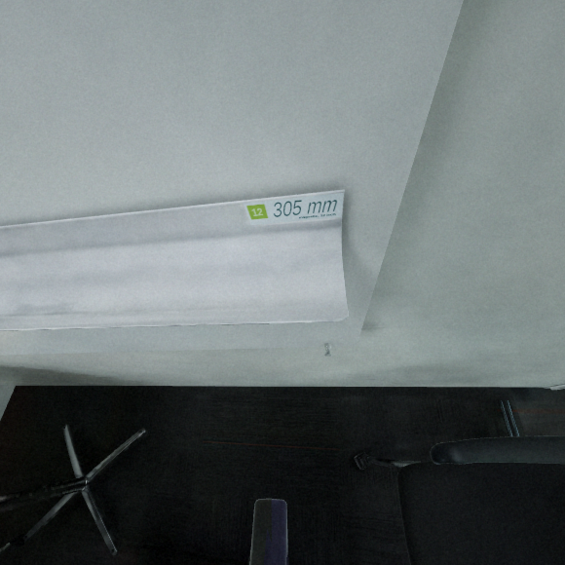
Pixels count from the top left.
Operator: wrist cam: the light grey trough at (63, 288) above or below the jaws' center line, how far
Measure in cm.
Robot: up 9.5 centimetres
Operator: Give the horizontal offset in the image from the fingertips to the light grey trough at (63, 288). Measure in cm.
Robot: left 14.0 centimetres
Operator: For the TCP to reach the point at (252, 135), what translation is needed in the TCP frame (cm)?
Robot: left 0.7 centimetres, then up 15.3 centimetres, then forward 0.6 centimetres
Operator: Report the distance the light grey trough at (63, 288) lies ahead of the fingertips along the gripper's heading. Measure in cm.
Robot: 7.1 centimetres
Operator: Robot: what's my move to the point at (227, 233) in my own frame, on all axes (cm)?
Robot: left 2.6 centimetres, then up 12.7 centimetres, then forward 5.1 centimetres
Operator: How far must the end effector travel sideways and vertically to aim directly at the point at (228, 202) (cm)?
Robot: left 2.2 centimetres, then up 13.7 centimetres
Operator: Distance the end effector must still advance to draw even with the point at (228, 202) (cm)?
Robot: 3.2 centimetres
